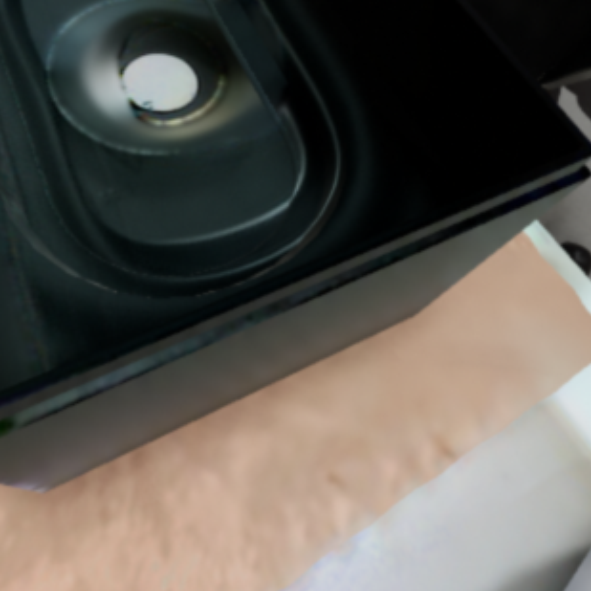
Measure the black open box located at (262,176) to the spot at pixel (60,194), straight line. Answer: around 0.050 metres
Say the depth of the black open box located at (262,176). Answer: around 0.133 metres
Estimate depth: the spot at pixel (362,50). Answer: around 0.135 metres
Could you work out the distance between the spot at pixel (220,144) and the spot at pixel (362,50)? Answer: around 0.045 metres
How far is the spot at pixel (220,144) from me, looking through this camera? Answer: around 0.133 metres
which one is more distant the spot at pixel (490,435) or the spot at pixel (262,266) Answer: the spot at pixel (490,435)
